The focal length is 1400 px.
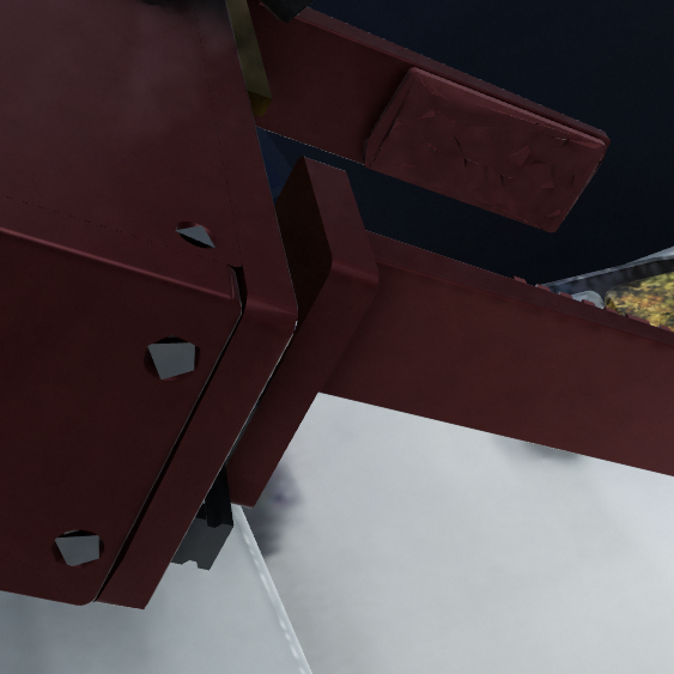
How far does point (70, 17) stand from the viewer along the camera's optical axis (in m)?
0.172

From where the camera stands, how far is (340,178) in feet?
0.581

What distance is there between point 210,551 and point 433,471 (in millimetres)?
101

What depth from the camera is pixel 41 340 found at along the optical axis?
0.443 ft

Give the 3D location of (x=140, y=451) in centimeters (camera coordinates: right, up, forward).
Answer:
(-2.0, -1.2, 14.5)

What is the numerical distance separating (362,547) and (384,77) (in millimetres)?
84

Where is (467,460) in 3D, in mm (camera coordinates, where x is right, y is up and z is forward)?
(24, -22, 253)

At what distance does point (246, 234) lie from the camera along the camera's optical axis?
147 millimetres

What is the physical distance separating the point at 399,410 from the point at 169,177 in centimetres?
6.1

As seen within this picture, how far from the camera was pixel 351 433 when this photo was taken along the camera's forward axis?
264 millimetres

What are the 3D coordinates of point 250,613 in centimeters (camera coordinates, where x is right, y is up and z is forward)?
(-1.2, -3.9, 20.2)

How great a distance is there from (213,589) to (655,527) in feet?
0.249

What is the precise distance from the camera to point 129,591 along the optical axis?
0.512 ft

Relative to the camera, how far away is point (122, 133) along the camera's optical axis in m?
0.153

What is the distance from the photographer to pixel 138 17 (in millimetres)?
182

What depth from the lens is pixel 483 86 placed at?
0.259m

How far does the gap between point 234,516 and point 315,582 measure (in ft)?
0.088

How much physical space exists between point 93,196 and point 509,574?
0.118 metres
